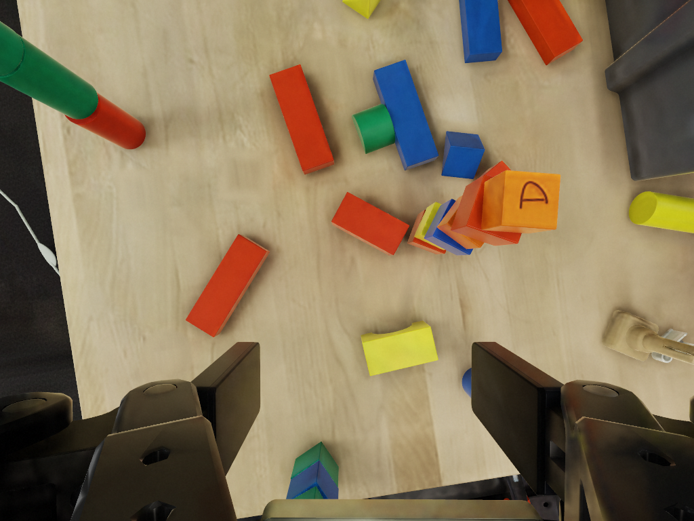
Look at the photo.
Query: Is the red plank block at (297, 96) less than 100 millimetres from the camera? Reply YES or NO.
Result: NO
Query: If I'm looking through this camera, how far away is the blue plank block at (415, 149)? Answer in a sentence.
Result: It's 306 millimetres away.
Query: Using depth, how far is the blue plank block at (415, 149) from the point at (656, 127)? Tell me briefly.
Result: Estimated: 197 millimetres.
Query: If you measured straight from the small blue block at (467, 158) to the red plank block at (297, 96) with a ruler, what would you get? Tell me briefly.
Result: About 160 millimetres.
Query: Say the depth of the small blue block at (467, 158). Tell me briefly.
Result: About 306 millimetres.
Query: What's the camera depth reading for the point at (552, 151)? Answer in a sentence.
Result: Its depth is about 322 millimetres.
Query: In this picture, how far from the camera is the point at (230, 317)? Answer in a sentence.
Result: It's about 321 millimetres away.
Query: The point at (594, 106) is how far from the camera? Tell me briefly.
Result: Close to 322 millimetres.
